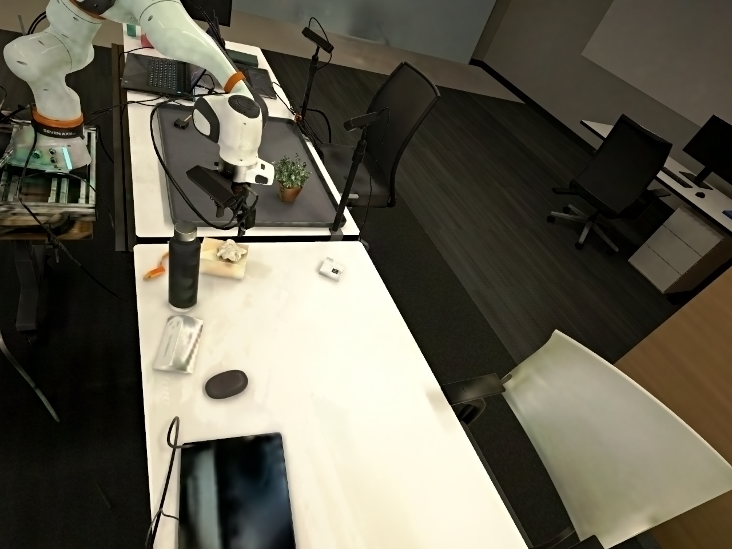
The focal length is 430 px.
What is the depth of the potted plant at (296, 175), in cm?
164.4
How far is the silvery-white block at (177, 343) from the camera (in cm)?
103.0
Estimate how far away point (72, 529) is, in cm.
130.1
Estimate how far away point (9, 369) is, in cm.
156.9
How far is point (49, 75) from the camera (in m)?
1.153
